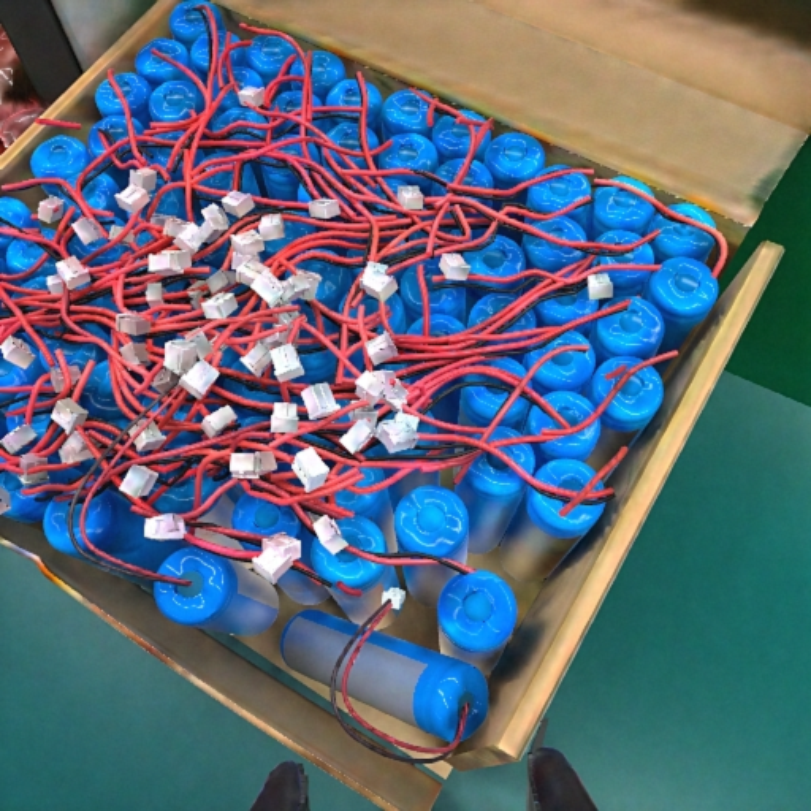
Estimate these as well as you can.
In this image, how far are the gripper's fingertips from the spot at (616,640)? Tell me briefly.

Roughly 15.4 cm.

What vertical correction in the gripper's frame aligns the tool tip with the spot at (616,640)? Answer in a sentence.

You'd move 8.4 cm down.

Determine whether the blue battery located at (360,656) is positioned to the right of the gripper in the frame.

no

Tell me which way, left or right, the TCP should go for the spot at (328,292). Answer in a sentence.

I'd say left.

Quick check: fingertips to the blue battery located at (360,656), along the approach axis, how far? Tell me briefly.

8.4 cm from the fingertips.

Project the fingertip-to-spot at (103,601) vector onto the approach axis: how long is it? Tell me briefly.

Roughly 8.2 cm.

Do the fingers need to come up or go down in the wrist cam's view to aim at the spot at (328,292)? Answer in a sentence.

It's up.

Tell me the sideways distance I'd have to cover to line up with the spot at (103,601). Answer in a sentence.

It comes to 7.7 cm left.

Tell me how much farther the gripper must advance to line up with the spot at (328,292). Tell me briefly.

About 13.9 cm.

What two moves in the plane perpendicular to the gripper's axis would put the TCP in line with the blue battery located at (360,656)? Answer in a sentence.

It's 1.5 cm left and 6.2 cm down.

